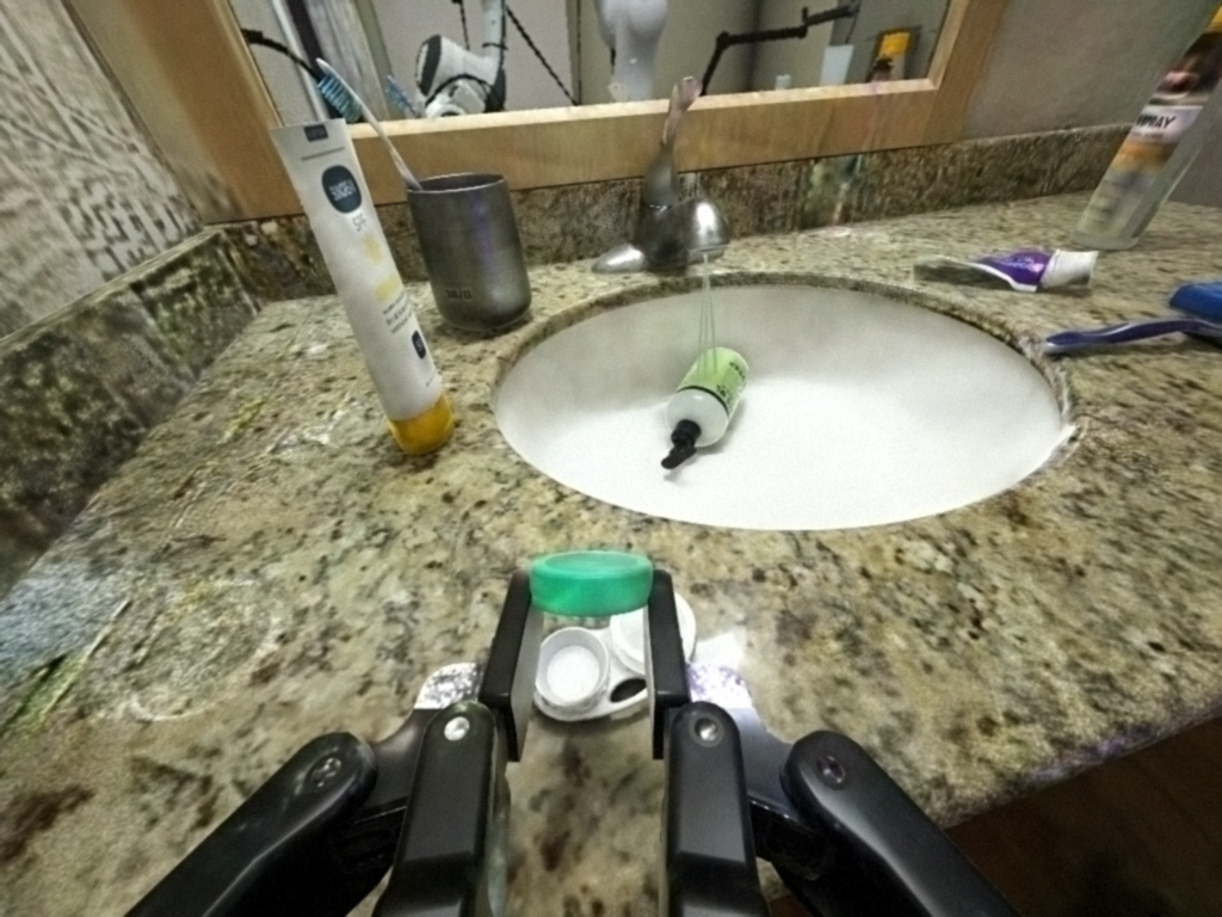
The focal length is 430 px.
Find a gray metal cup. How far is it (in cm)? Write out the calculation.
Position in the image: (476, 283)
Opposite edges: (453, 174), (488, 329)
Apparent size = √((488 - 453)² + (329 - 174)²) = 159 px
Actual size ≈ 13.4 cm
Distance = focal length × actual size / apparent size = 430 × 13.4 / 159 = 36.2 cm
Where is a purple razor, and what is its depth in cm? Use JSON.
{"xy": [1186, 325], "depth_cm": 29.5}
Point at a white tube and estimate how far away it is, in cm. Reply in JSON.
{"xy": [371, 296], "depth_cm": 20.3}
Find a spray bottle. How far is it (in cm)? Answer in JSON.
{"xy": [1103, 219], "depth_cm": 45.4}
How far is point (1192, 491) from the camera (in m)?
0.209
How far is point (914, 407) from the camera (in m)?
0.434
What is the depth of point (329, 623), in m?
0.180
